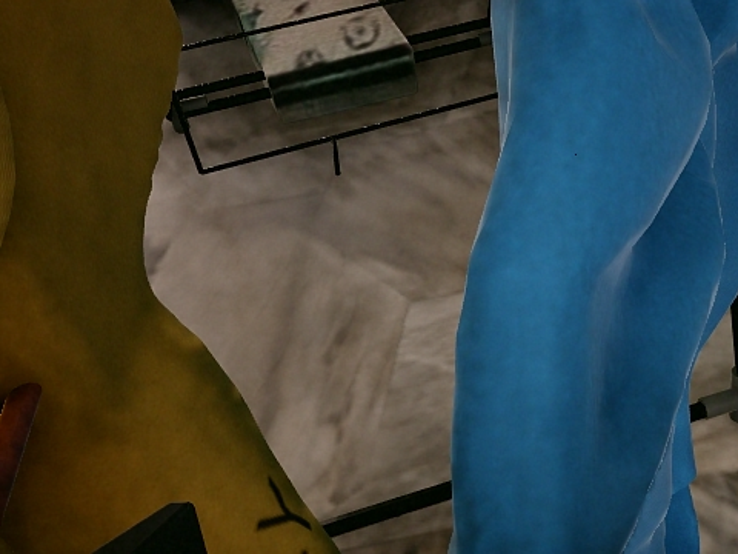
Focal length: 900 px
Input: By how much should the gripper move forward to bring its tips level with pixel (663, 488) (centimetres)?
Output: 21.4
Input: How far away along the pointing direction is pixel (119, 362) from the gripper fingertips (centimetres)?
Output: 13.0
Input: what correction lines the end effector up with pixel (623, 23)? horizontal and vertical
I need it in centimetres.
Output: 1.2 right, 5.4 up
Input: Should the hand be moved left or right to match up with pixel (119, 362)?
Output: left
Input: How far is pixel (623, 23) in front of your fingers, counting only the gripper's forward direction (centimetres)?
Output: 4.7
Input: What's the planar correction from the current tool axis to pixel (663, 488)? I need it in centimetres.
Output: 6.3 right, 17.4 down
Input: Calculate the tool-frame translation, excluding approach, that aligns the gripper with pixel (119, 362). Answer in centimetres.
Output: 11.6 left, 5.9 down
